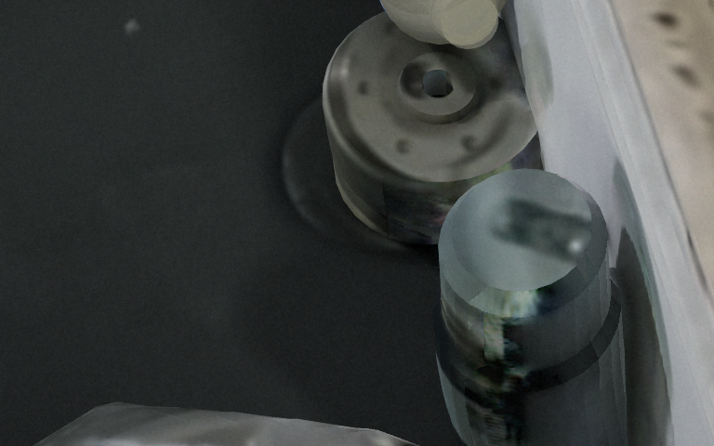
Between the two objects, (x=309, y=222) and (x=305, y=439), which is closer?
(x=305, y=439)

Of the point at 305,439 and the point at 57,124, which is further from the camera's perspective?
the point at 57,124

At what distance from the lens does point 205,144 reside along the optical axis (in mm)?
1206

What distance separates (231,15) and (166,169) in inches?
3.91

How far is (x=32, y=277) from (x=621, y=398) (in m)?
0.32

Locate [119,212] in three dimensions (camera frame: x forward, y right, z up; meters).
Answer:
(1.188, -0.120, 0.005)

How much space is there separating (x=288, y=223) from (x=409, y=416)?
4.85 inches

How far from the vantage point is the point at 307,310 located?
3.789ft

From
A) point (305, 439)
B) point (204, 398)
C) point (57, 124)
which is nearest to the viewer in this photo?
point (305, 439)

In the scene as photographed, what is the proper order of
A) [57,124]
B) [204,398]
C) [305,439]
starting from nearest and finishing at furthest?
1. [305,439]
2. [204,398]
3. [57,124]

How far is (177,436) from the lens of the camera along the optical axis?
822 millimetres

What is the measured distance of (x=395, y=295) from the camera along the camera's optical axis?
3.797 feet

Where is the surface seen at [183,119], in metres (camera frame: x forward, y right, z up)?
(1.214, -0.089, 0.053)

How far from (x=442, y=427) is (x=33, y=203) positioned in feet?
0.79

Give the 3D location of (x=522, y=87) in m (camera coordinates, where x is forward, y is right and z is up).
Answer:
(1.134, 0.079, 0.065)

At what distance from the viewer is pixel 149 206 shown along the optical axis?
1189 mm

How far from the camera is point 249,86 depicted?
48.12 inches

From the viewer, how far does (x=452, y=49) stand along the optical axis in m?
1.15

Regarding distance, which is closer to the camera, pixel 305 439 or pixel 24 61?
pixel 305 439

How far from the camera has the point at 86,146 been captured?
1.21 metres

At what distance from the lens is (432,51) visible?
3.763 ft

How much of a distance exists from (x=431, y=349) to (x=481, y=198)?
218 mm

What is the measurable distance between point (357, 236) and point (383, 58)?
0.09 metres
